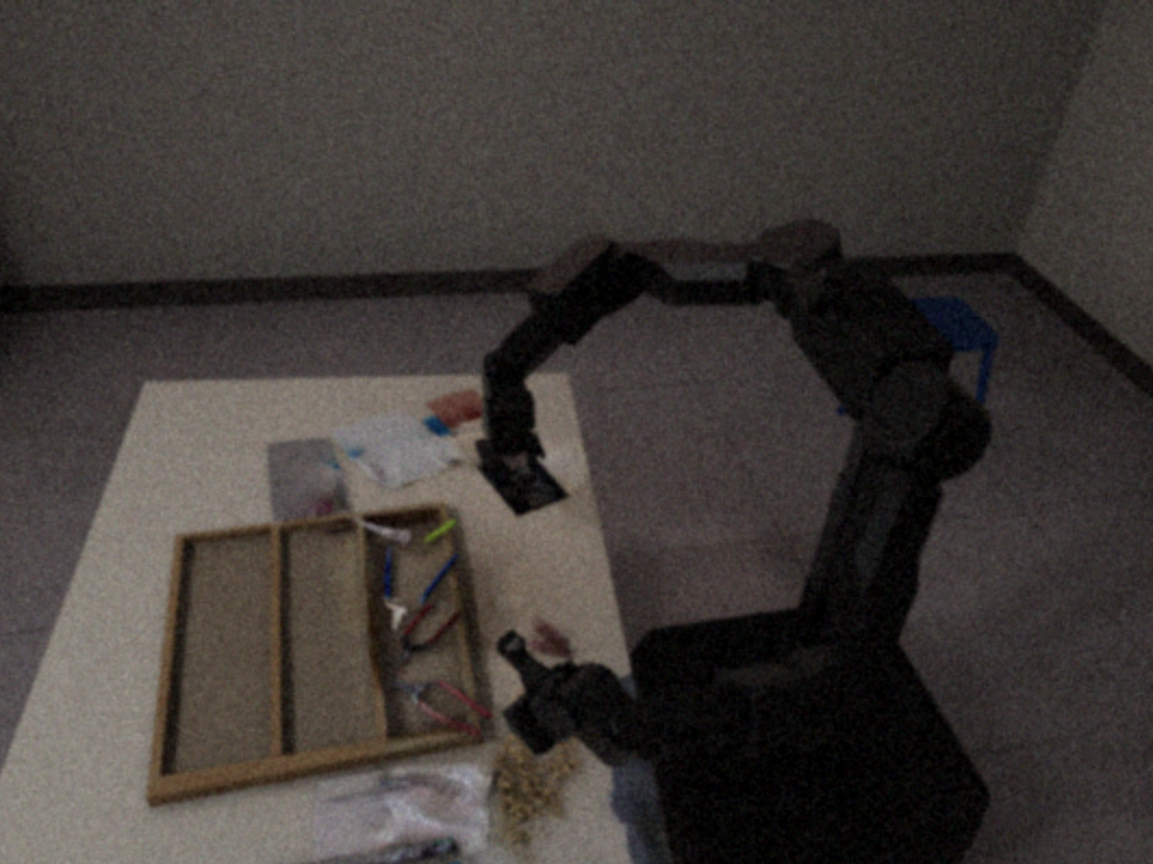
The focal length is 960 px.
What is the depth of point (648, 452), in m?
2.985
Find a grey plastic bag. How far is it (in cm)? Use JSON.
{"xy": [300, 474], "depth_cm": 164.8}
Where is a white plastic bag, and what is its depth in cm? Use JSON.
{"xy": [398, 448], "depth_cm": 174.0}
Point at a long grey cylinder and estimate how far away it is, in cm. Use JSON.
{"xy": [411, 856], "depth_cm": 114.0}
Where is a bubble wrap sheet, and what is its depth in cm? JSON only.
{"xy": [400, 795], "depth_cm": 121.4}
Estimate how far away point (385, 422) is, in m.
1.796
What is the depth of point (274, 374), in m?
3.080
